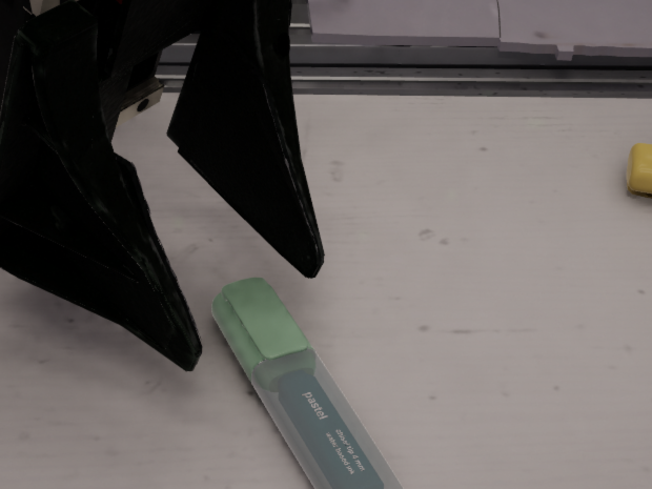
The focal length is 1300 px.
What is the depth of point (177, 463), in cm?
42.6
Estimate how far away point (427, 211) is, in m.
0.53
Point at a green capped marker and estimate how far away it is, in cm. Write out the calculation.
Position in the image: (337, 456)
Endpoints: (306, 474), (370, 434)
Apparent size = √((370 - 306)² + (474 - 434)²) = 75 px
Physical size ≈ 2.5 cm
Depth = focal length × physical size / apparent size = 1300 × 2.5 / 75 = 43.3 cm
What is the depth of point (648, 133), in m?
0.58
